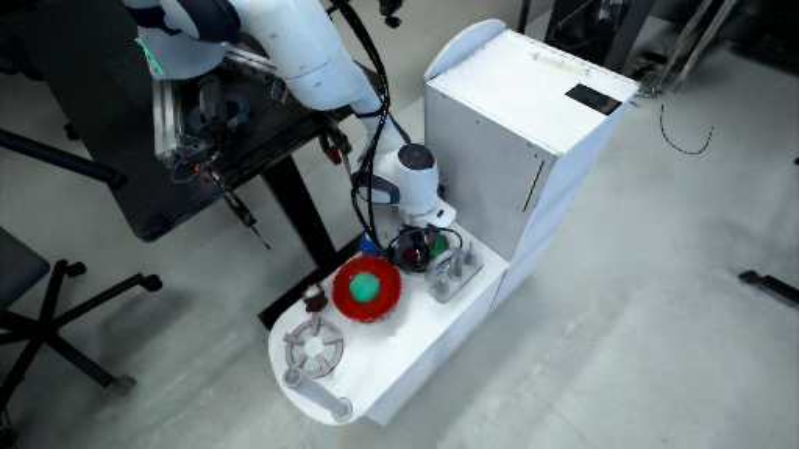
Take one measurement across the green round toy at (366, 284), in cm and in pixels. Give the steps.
Actual span: about 6.7 cm
Endpoints: (353, 297), (375, 276)
Span in pixels = sqrt((375 - 353)^2 + (297 - 276)^2) = 30 px
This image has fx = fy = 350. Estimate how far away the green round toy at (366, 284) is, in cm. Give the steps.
Distance from the camera = focal length * actual span / span in pixels = 350 * 6.7 / 30 = 78.2 cm
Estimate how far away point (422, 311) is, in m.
0.82
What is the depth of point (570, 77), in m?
0.67
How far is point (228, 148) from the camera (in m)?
0.71
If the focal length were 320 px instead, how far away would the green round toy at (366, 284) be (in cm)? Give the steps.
Distance from the camera = focal length * actual span / span in pixels = 320 * 6.7 / 30 = 71.5 cm
